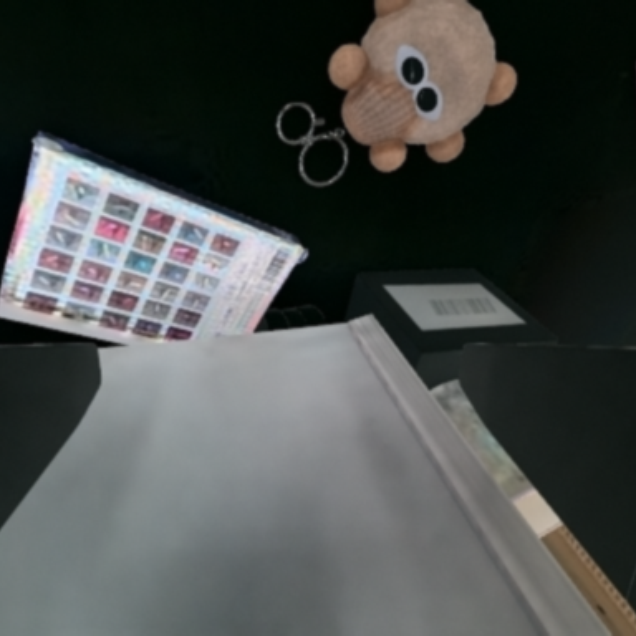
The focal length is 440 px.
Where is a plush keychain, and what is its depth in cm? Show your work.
Pixel: (444, 68)
Edge pixels: (364, 35), (467, 124)
Span in pixels = sqrt((467 - 364)**2 + (124 - 35)**2) = 136 px
Actual span ~ 6.3 cm
Distance from the camera = focal length * actual span / span in pixels = 440 * 6.3 / 136 = 20.4 cm
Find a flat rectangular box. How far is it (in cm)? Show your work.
Pixel: (159, 252)
Edge pixels: (16, 223), (282, 282)
Span in pixels = sqrt((282 - 16)**2 + (282 - 223)**2) = 272 px
Actual span ~ 14.6 cm
Distance from the camera = focal length * actual span / span in pixels = 440 * 14.6 / 272 = 23.6 cm
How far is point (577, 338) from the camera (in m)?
0.442
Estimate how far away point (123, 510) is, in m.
0.154
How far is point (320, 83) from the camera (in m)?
0.230
